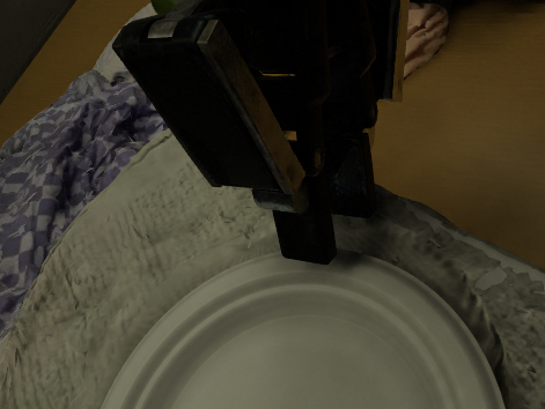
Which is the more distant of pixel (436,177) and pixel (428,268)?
Pixel (436,177).
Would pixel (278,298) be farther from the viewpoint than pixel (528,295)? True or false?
True.
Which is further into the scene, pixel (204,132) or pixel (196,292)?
Pixel (196,292).
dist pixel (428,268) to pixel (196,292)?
10.5 cm.
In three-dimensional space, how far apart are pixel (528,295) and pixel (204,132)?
13.2 cm.
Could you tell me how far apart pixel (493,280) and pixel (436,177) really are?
23.9 cm.
